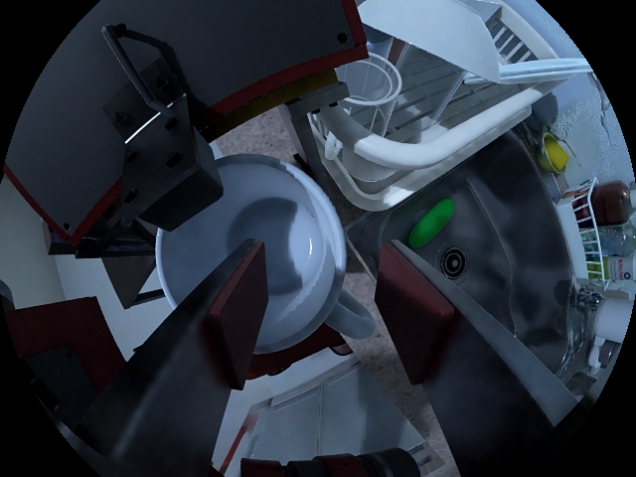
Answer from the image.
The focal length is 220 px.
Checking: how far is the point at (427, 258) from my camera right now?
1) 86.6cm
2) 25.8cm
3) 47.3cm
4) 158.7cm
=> 3)
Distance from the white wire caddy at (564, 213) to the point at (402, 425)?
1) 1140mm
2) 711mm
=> 2)
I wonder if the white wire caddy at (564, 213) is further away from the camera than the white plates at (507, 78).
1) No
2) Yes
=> 2)
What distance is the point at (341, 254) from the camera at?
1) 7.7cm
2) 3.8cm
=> 1)
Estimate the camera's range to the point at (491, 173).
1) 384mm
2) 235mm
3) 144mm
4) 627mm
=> 1)
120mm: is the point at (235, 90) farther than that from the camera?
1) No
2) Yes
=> 1)
